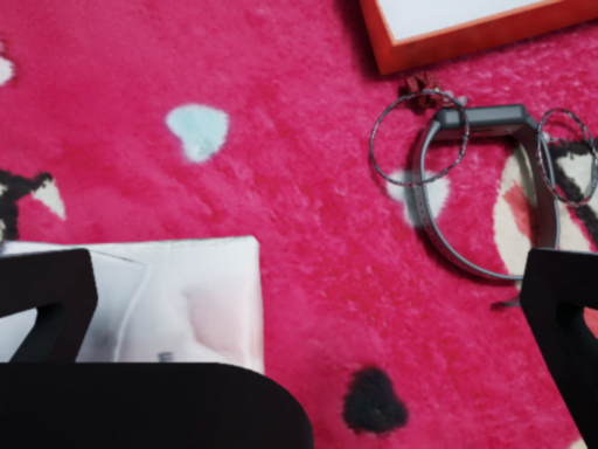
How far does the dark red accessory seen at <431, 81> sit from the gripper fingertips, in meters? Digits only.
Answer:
0.164
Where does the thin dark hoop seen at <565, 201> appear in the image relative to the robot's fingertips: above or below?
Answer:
Above.
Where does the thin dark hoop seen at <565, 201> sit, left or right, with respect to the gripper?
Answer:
right
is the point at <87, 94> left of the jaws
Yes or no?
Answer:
Yes.
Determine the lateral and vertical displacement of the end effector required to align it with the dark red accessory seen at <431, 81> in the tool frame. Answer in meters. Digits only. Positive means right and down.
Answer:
0.065, -0.032
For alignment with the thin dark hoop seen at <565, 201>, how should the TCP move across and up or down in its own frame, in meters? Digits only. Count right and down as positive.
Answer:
0.124, 0.020
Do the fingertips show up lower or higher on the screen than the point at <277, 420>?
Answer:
Higher.
